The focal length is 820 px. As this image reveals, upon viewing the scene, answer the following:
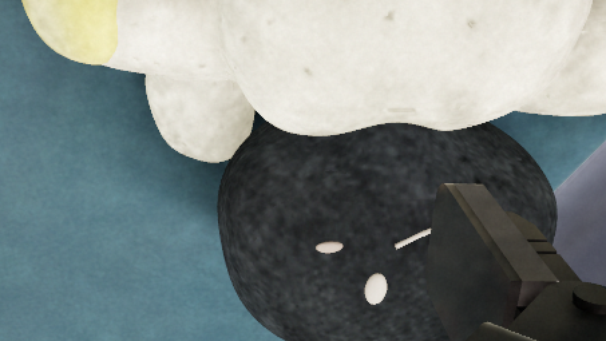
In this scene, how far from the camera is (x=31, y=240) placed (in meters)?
0.259

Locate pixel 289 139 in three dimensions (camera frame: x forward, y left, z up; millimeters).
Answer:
(204, 3, 8)

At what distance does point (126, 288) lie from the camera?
0.898 ft

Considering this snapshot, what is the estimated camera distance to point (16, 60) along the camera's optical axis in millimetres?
223

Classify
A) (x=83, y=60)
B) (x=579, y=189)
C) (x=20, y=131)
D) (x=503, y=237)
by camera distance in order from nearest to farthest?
(x=503, y=237), (x=83, y=60), (x=20, y=131), (x=579, y=189)

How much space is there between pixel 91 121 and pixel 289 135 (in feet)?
0.218

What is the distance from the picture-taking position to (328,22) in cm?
17.8

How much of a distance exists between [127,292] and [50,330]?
3.4cm

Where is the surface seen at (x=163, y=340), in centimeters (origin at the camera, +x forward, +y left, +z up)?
(28.9, 5.0, -6.1)

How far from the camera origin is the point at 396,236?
0.190m

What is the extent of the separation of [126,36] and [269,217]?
0.055 metres

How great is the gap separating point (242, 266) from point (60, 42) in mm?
70

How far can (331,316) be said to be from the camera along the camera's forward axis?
0.200m

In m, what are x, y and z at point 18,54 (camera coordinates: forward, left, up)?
(0.222, 0.079, 0.032)

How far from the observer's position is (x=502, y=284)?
11.6 cm

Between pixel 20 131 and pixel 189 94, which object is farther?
pixel 20 131

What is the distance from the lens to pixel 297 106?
19.1cm

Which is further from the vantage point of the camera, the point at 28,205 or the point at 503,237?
the point at 28,205

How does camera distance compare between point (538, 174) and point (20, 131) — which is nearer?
point (538, 174)

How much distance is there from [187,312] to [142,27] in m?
0.121

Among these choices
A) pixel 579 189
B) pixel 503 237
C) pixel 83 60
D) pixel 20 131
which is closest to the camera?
pixel 503 237

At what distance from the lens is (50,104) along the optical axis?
232mm
